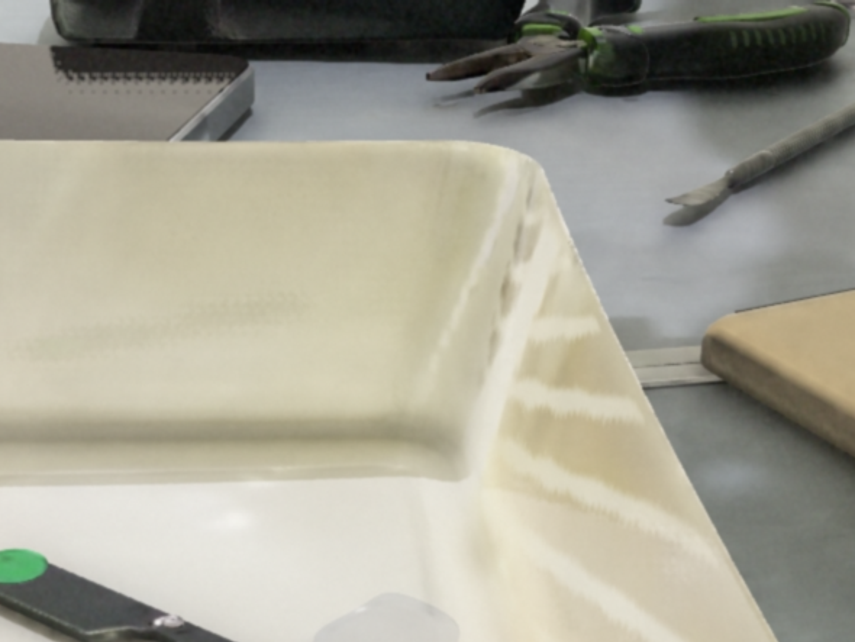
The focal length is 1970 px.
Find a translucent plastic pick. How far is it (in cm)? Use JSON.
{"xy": [380, 631], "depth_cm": 24.0}
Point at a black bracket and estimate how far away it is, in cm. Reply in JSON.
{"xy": [21, 580], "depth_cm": 24.5}
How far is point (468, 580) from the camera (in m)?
0.255
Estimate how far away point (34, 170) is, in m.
0.269
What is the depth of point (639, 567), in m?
0.197
